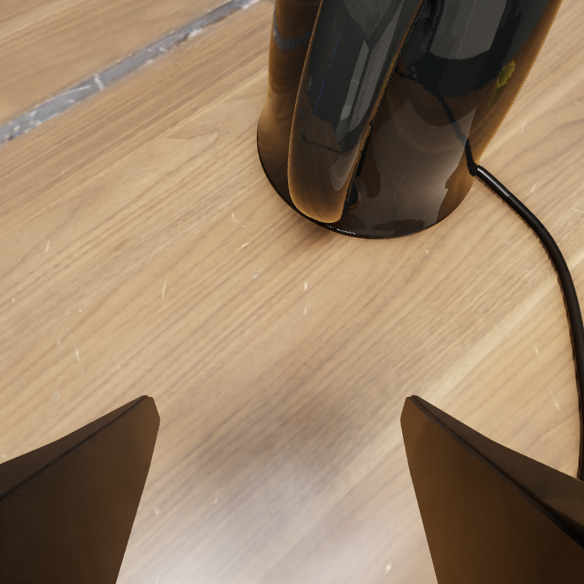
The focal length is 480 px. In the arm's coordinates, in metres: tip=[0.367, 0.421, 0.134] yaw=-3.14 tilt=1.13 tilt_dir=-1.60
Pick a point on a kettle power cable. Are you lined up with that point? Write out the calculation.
Kettle power cable: at (576, 318)
Going straight down, the gripper lands at: (269, 448)
Offset right in the image ≈ 0.209 m
Offset up in the image ≈ 0.086 m
Image right, in the arm's axes = (cos(yaw), sin(yaw)) = (cos(-3.14), sin(-3.14)) = (-1.000, -0.002)
Image up, in the arm's axes = (-sin(yaw), cos(yaw)) = (0.002, -1.000)
Move = offset right * image right + offset up * image up = 0.209 * (-1.000, -0.002) + 0.086 * (0.002, -1.000) = (-0.209, -0.086) m
Target = tip + move = (0.367, 0.421) + (-0.209, -0.086) = (0.158, 0.335) m
Length of the move = sqrt((-0.209)^2 + (-0.086)^2) = 0.226 m
Lined up (within 0.02 m)? 0.226 >= 0.02, so no
